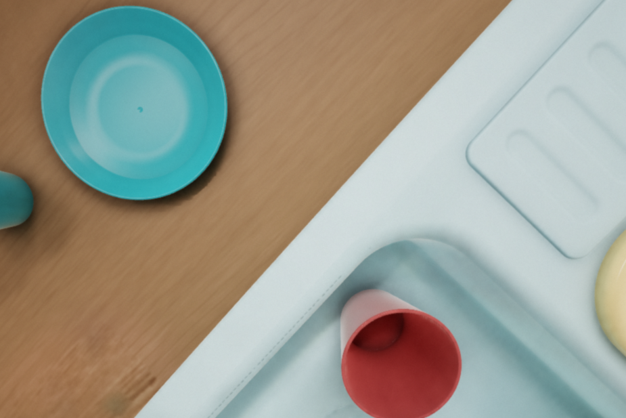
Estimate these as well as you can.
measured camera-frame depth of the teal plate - 21.2 centimetres
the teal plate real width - 9.9 centimetres
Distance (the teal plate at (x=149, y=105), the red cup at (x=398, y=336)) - 17.9 centimetres
